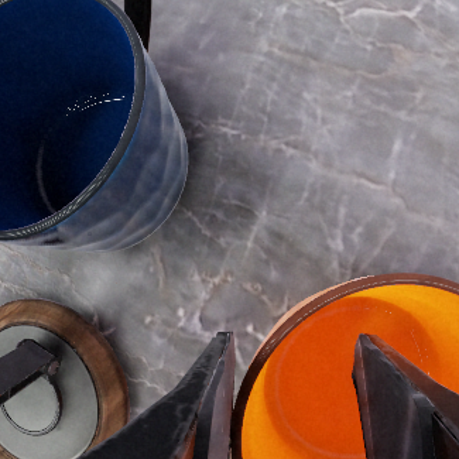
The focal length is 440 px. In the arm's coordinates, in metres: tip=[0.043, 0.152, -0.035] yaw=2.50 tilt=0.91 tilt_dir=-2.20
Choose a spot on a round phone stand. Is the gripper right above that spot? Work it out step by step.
Round phone stand: pixel (61, 376)
Where the gripper would land: (287, 314)
Error right in the picture ~ -0.101 m
Error up in the picture ~ -0.032 m
Picture right, in the arm's axes = (cos(yaw), sin(yaw)) = (cos(2.50), sin(2.50)) = (-0.801, 0.598)
Picture up, in the arm's axes = (-sin(yaw), cos(yaw)) = (-0.598, -0.801)
Move = error right * picture right + error up * picture up = -0.101 * (-0.801, 0.598) + (-0.032) * (-0.598, -0.801) = (0.100, -0.035) m
Goal = tip + move = (0.043, 0.152) + (0.100, -0.035) = (0.143, 0.117) m
Length of the move = sqrt(0.100**2 + (-0.035)**2) = 0.106 m
Lined up (within 0.02 m)? 0.106 >= 0.02, so no
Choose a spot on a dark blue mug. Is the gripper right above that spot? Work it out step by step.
Dark blue mug: pixel (84, 144)
Where the gripper would land: (287, 314)
Error right in the picture ~ -0.095 m
Error up in the picture ~ 0.077 m
Picture right, in the arm's axes = (cos(yaw), sin(yaw)) = (cos(2.50), sin(2.50)) = (-0.801, 0.598)
Picture up, in the arm's axes = (-sin(yaw), cos(yaw)) = (-0.598, -0.801)
Move = error right * picture right + error up * picture up = -0.095 * (-0.801, 0.598) + 0.077 * (-0.598, -0.801) = (0.030, -0.118) m
Goal = tip + move = (0.043, 0.152) + (0.030, -0.118) = (0.073, 0.034) m
Length of the move = sqrt(0.030**2 + (-0.118)**2) = 0.122 m
Lined up (within 0.02 m)? 0.122 >= 0.02, so no
